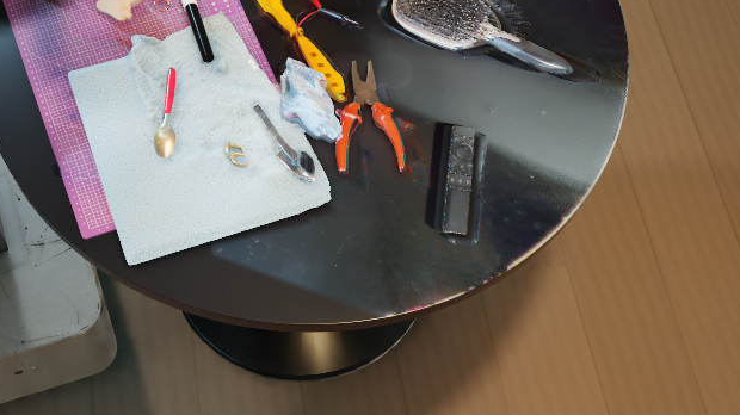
Q: More than 8 feet between the camera and the yellow voltage tester @ (x=331, y=72)?
A: no
Q: Are the camera and the spoon @ (x=167, y=140) separated by more than 3 feet?
A: yes
Q: Using depth, how far is the spoon @ (x=167, y=140) from the orange handled pliers @ (x=353, y=117)?
A: around 0.8 feet
Q: Nearer to camera: the light blue towel @ (x=265, y=189), or the surface at (x=93, y=329)?
A: the light blue towel @ (x=265, y=189)
Q: If I drew a straight line from the yellow voltage tester @ (x=331, y=72) to the light blue towel @ (x=265, y=189), how long would it be?
A: around 0.6 feet
Q: Tell me the distance from the viewpoint to the orange handled pliers @ (x=353, y=117).
A: around 4.6 feet
